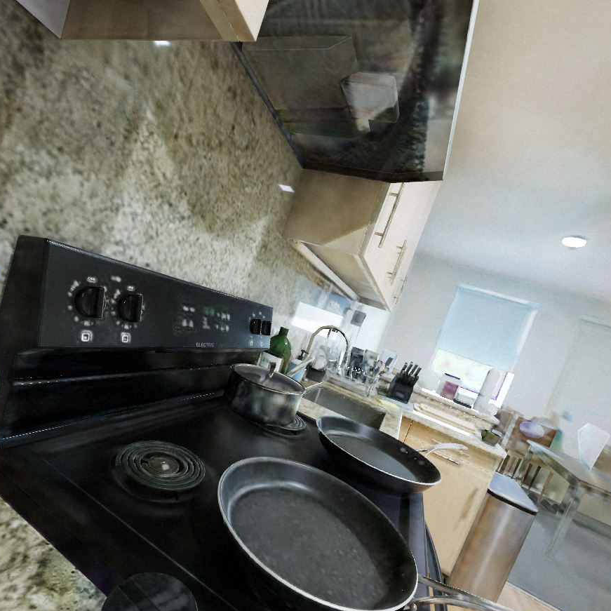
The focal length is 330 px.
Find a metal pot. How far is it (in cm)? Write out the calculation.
Pixel: (256, 403)
Endpoints: (225, 387), (296, 411)
Apparent span = √((296 − 225)² + (411 − 387)²) = 75 px
Actual span ≈ 19.6 cm
Depth = focal length × actual span / apparent span = 330 × 19.6 / 75 = 86.2 cm
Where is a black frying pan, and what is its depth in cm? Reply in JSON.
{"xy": [264, 499], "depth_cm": 51.6}
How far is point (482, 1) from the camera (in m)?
1.23
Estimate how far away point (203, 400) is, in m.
0.88
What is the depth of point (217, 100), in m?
0.69
